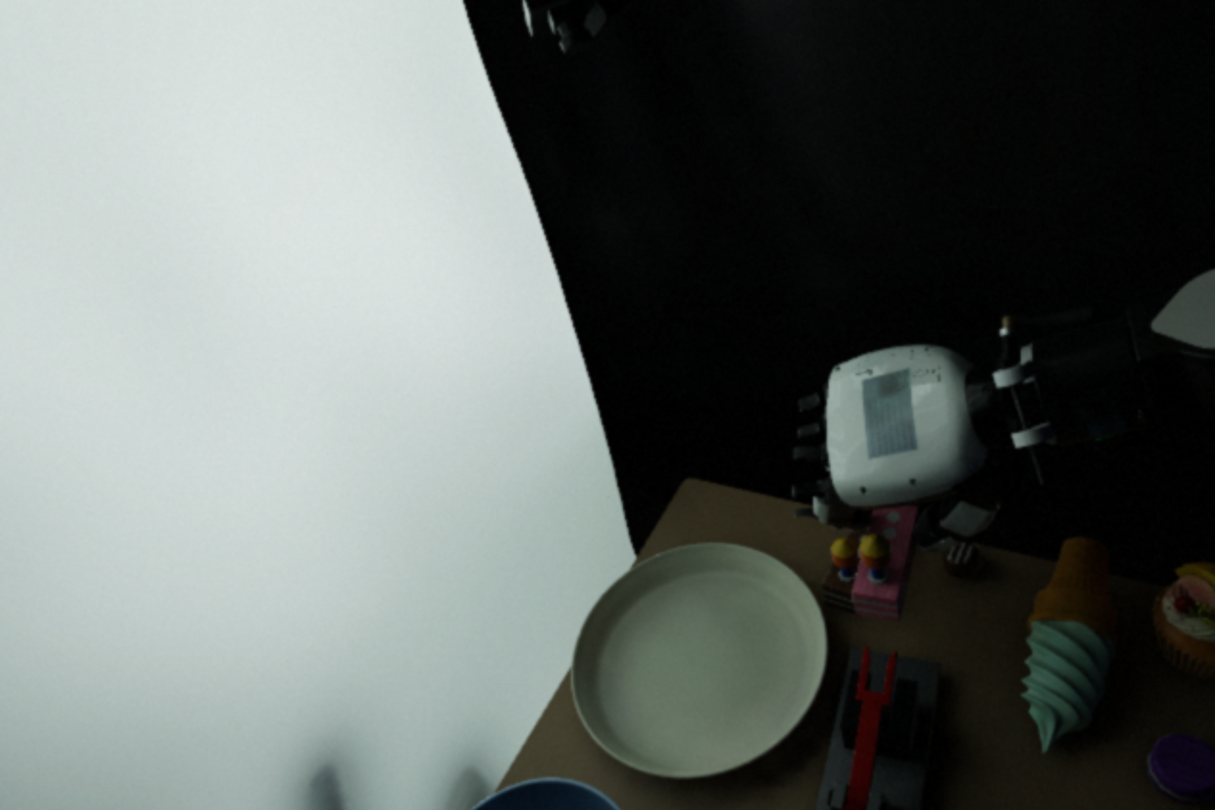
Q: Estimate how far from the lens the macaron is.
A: About 50.8 cm.
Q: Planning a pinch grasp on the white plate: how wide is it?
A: About 19.8 cm.
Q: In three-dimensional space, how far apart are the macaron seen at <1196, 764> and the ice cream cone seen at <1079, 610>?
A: About 10.9 cm.
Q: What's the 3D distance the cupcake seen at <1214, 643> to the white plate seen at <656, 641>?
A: About 38.8 cm.
